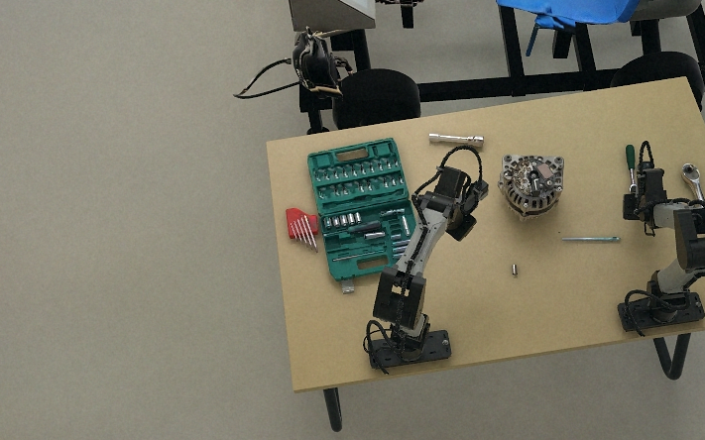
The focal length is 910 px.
The estimated depth of the large ratchet wrench located at (693, 172) from the camera is 2.4 m.
Relative to the camera, point (588, 172) sits at a depth of 2.4 m.
From the lens, the silver alternator located at (524, 198) is about 2.3 m away.
Looking through the camera, the large socket located at (478, 141) is about 2.5 m away.
The actual distance between the silver alternator located at (524, 198) and the large ratchet wrench located at (693, 172) is close to 0.5 m.
